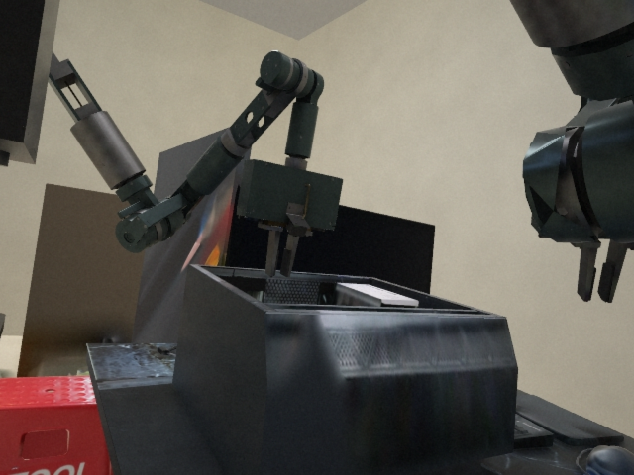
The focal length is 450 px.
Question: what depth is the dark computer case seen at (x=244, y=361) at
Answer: approximately 47.3 cm

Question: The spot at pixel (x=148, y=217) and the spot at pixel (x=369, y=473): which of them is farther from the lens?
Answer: the spot at pixel (x=148, y=217)

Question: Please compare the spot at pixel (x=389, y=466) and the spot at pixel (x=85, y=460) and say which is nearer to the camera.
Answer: the spot at pixel (x=389, y=466)

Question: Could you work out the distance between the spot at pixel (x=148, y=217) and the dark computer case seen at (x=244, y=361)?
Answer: approximately 34.8 cm

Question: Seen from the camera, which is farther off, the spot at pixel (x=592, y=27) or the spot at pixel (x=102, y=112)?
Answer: the spot at pixel (x=102, y=112)

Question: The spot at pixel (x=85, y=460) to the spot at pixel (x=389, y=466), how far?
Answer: approximately 132.8 cm

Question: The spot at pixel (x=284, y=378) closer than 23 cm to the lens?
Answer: no

